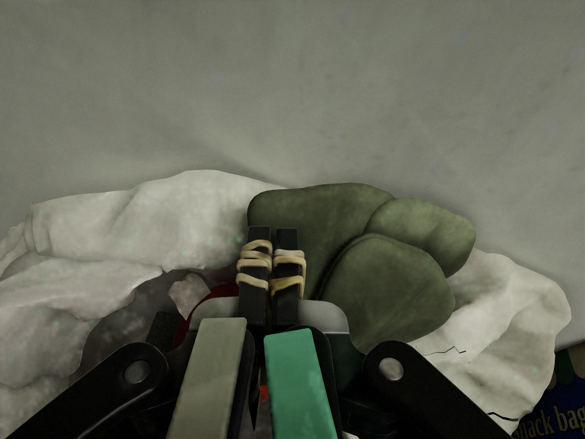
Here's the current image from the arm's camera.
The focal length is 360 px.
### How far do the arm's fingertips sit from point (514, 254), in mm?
From the fingertips, the distance to point (514, 254) comes to 135 millimeters.

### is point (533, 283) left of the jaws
nope

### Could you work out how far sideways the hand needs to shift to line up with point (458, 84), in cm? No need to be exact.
Relative to the jaws, the side-to-side position of point (458, 84) is 6 centimeters right.

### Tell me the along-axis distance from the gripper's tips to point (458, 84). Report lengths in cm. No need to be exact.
The forward distance from the fingertips along the approach axis to point (458, 84) is 4 centimeters.

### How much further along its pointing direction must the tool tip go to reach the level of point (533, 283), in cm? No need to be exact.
The remaining forward travel before the fingers are even with point (533, 283) is 4 centimeters.

